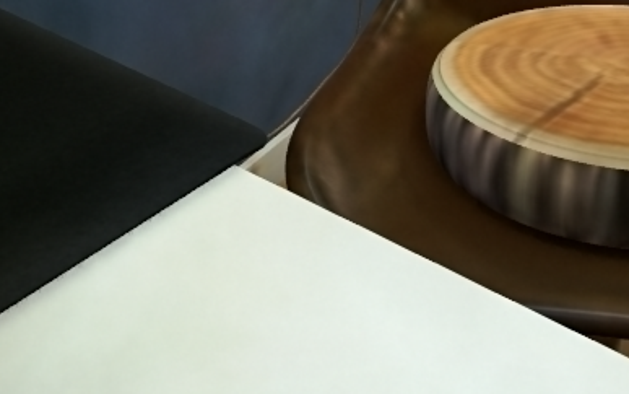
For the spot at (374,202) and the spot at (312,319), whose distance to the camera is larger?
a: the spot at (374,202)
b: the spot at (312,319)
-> a
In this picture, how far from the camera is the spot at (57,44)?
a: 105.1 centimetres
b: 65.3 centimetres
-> b
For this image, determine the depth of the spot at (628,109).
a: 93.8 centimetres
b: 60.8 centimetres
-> a
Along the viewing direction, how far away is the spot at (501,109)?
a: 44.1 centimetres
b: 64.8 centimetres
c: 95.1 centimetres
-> c
